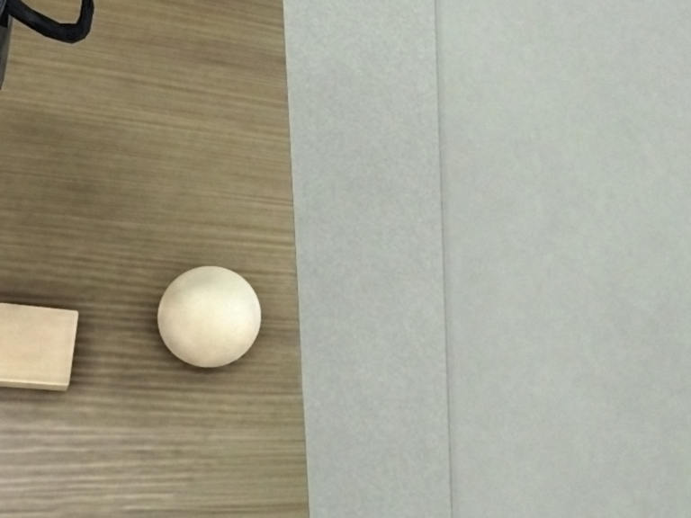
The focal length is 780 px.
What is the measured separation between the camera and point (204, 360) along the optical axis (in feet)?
1.004

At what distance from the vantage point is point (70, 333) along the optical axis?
0.993 feet

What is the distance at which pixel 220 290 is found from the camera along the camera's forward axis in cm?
30.3

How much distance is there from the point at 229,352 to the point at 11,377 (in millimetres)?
81

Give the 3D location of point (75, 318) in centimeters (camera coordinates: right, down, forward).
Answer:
(-10.5, 2.3, 30.5)

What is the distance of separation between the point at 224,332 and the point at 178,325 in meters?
0.018

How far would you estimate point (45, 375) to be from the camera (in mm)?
295

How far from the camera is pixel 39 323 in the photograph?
0.299 metres

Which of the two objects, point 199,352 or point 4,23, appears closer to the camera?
point 4,23

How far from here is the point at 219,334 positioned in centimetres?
30.0

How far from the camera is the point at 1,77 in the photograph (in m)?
0.273

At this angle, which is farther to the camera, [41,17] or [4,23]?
[4,23]

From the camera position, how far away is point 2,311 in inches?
11.62

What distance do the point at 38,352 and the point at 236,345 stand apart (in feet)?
0.244

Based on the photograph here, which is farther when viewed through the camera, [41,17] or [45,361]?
[45,361]

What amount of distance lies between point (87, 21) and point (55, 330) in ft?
0.501

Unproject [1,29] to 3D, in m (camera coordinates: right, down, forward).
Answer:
(-0.109, -0.073, 0.247)

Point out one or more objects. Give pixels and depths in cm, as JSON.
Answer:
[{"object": "cream ball", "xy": [190, 324], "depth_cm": 29.8}]
